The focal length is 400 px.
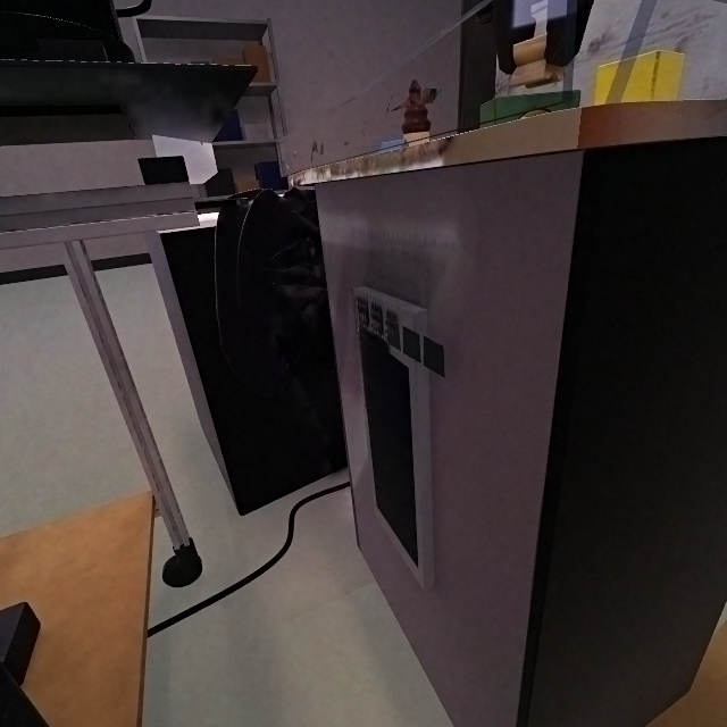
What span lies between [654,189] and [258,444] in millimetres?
650

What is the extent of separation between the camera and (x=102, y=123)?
0.191 meters

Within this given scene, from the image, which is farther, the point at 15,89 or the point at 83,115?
the point at 83,115

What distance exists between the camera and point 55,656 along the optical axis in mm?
352

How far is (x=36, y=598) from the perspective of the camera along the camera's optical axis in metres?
0.407

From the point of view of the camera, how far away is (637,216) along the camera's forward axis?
0.151 m

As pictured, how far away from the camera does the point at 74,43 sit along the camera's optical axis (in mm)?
162

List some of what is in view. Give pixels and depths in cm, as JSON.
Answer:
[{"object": "grey rectangular panel", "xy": [390, 336], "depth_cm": 30.2}]

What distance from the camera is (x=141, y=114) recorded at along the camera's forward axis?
194 millimetres

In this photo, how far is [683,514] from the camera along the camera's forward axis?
261 mm

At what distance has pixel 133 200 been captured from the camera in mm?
181

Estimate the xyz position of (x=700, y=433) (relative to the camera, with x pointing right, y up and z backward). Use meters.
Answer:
(0.194, -0.040, -0.232)

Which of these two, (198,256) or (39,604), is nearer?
(39,604)

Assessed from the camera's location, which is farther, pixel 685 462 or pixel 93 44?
pixel 685 462

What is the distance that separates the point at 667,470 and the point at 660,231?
0.481ft

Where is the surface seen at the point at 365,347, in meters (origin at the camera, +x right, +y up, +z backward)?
(0.002, 0.015, -0.356)

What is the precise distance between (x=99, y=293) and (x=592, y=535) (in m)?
0.489

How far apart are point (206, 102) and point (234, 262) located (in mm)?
386
